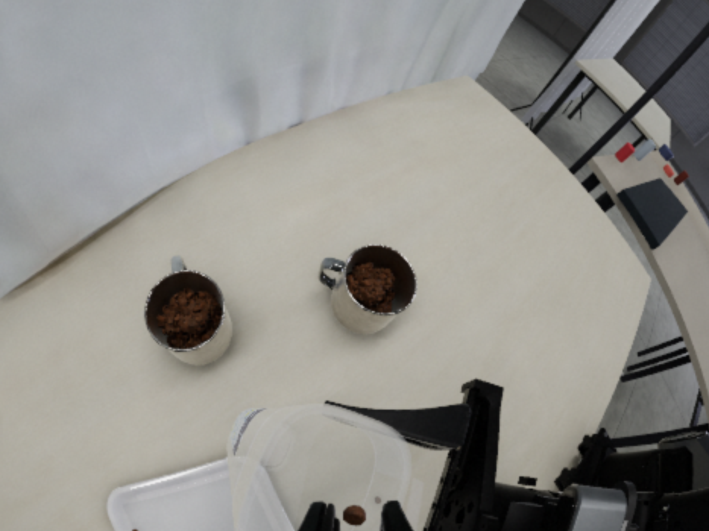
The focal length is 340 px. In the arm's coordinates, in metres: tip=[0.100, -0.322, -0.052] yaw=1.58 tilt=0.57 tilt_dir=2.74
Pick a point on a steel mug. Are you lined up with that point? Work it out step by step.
Steel mug: pixel (371, 323)
Going straight down, the gripper lands at: (355, 519)
Gap right in the picture ≈ 0.072 m
Gap up in the picture ≈ 0.143 m
Picture right, in the arm's axes = (cos(yaw), sin(yaw)) = (cos(1.58), sin(1.58)) = (-0.009, 1.000)
Picture up, in the arm's axes = (-sin(yaw), cos(yaw)) = (-1.000, -0.009)
Move = gap right × picture right + gap up × picture up = 0.072 × (-0.009, 1.000) + 0.143 × (-1.000, -0.009) = (-0.144, 0.071) m
Target = tip + move = (0.100, -0.322) + (-0.144, 0.071) = (-0.044, -0.251) m
Distance to move = √((-0.144)² + 0.071²) = 0.161 m
Lined up (within 0.02 m)? 0.161 ≥ 0.02, so no
